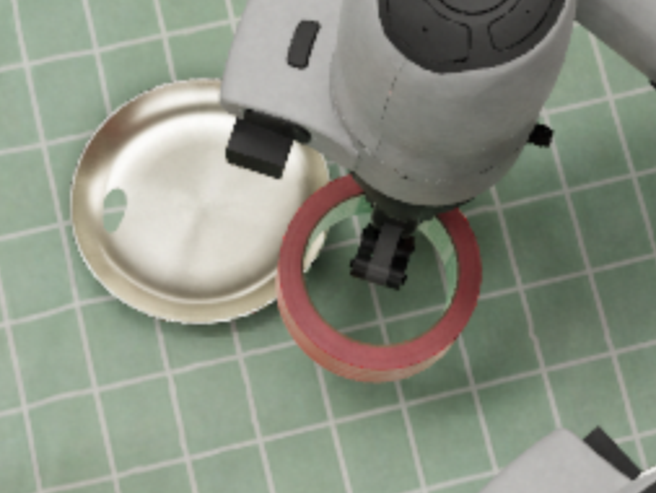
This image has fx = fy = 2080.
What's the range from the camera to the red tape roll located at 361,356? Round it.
102 cm
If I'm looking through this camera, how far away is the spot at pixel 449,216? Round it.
104 cm
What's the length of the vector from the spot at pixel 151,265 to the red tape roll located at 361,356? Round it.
16 cm
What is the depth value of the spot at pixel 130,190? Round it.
115 cm
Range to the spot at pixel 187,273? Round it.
113 cm
